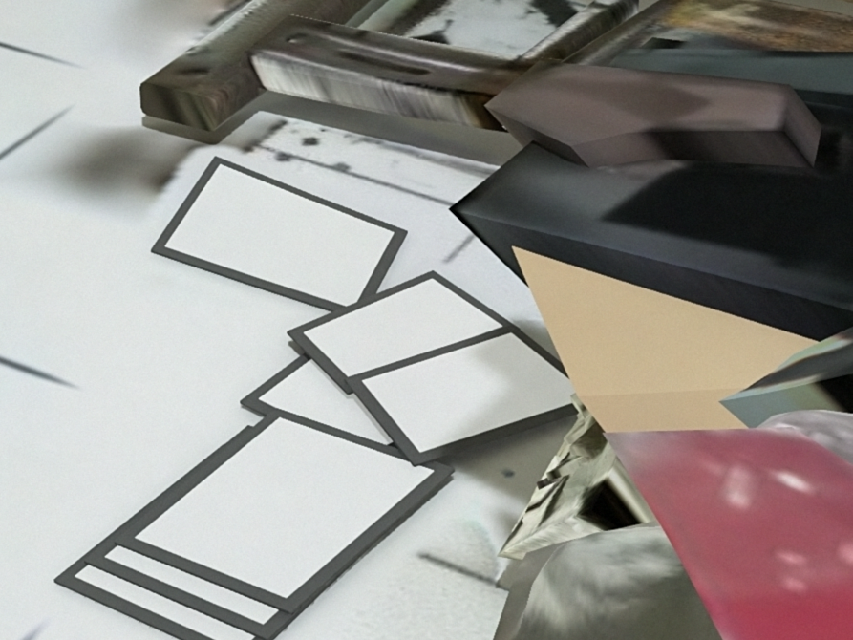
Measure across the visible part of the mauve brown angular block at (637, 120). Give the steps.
True span ≈ 15.2 cm
Edge pixels: (486, 107), (819, 136)
Span in the image = √((819 − 486)² + (136 − 107)²) = 334 px
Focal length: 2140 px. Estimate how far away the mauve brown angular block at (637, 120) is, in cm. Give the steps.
Depth = focal length × true span ÷ span in the image = 2140 × 15.2 ÷ 334 = 97.4 cm
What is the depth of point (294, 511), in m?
1.07
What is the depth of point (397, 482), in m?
1.09
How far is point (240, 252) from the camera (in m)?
1.28
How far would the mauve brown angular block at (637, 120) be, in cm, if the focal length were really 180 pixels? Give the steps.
Depth = focal length × true span ÷ span in the image = 180 × 15.2 ÷ 334 = 8.2 cm
